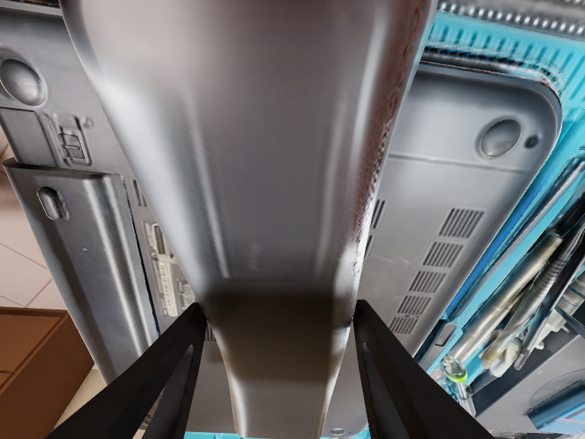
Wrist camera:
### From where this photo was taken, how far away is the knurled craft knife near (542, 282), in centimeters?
16.5

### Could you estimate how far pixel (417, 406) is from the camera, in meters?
0.056

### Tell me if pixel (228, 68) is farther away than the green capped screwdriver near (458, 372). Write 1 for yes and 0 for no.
0

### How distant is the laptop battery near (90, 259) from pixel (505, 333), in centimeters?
27.9

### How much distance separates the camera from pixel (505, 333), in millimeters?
192

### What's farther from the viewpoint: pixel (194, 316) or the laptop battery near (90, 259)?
laptop battery near (90, 259)

